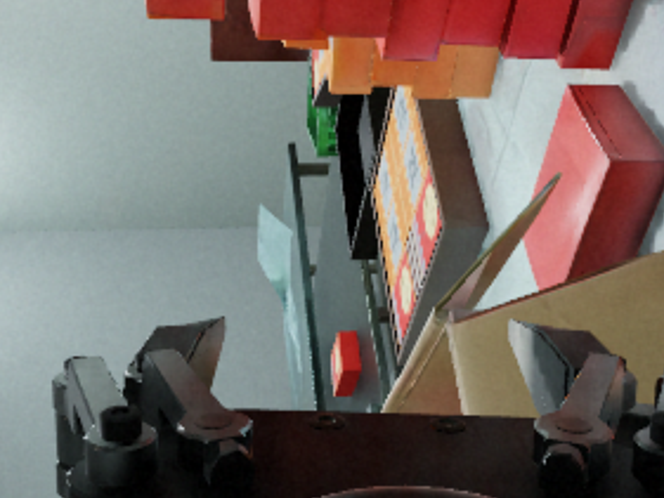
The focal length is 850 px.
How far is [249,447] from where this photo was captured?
0.124 meters

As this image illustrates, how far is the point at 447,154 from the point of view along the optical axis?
1.007m

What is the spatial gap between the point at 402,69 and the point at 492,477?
0.812 metres

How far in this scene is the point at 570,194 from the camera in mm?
618

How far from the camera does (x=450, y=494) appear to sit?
9.3 cm

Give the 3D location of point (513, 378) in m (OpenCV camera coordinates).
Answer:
(0.083, 0.059, 0.394)

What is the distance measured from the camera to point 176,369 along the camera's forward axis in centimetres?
14.6

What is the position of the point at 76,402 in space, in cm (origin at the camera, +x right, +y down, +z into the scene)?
(-4.2, 2.5, 14.2)

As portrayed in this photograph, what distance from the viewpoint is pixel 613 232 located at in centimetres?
60.4

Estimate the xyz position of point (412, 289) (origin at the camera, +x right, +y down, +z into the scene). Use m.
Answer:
(0.106, 0.052, 1.128)

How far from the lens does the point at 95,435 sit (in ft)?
0.393

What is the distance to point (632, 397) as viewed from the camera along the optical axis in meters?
0.163

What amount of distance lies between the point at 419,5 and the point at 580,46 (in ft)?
0.424

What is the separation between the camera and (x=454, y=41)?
0.632 m
